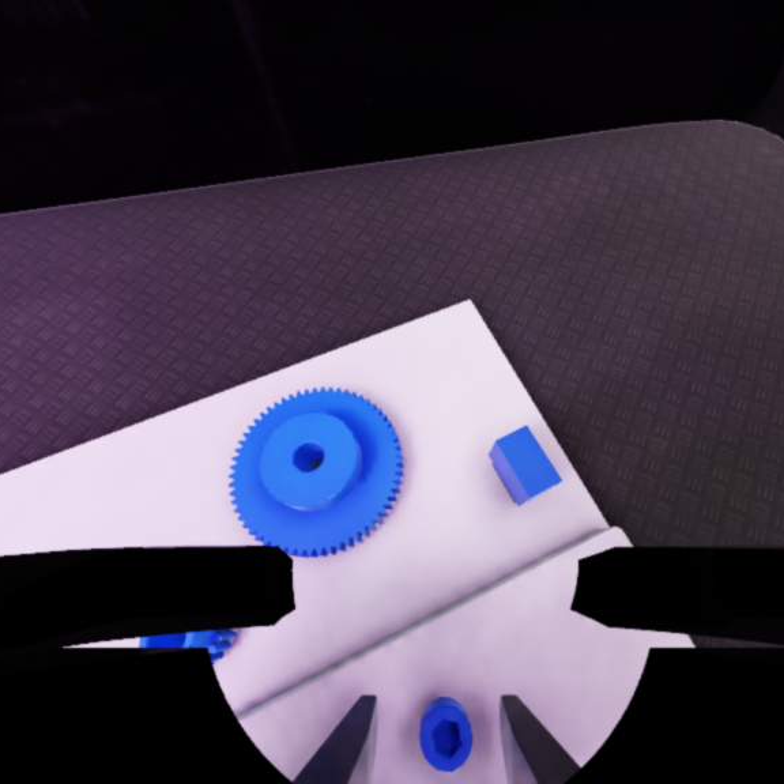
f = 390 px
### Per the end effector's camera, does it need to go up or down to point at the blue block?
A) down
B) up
B

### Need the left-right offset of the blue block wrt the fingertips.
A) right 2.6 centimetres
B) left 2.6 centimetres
A

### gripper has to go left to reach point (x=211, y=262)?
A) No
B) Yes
B

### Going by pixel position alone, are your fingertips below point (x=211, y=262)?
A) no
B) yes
B

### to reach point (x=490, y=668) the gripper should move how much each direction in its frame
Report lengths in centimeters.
Right 1.5 centimetres, then up 0.2 centimetres, then forward 1.4 centimetres.

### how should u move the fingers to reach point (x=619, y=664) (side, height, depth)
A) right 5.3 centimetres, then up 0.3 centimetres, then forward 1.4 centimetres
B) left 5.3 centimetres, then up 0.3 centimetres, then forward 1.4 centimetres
A

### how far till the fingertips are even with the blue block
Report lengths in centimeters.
2.5 centimetres.

